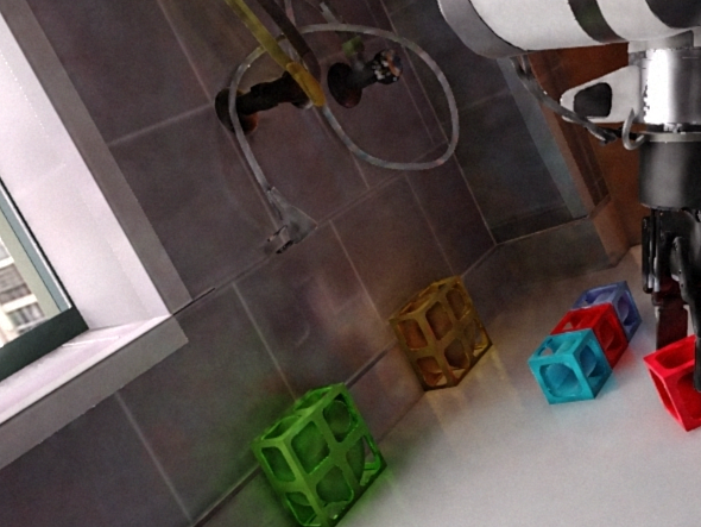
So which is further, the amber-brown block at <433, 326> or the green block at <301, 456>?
the amber-brown block
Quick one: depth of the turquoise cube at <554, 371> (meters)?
0.698 metres
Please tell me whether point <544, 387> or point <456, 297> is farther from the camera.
point <456, 297>
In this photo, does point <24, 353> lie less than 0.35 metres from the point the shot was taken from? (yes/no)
no
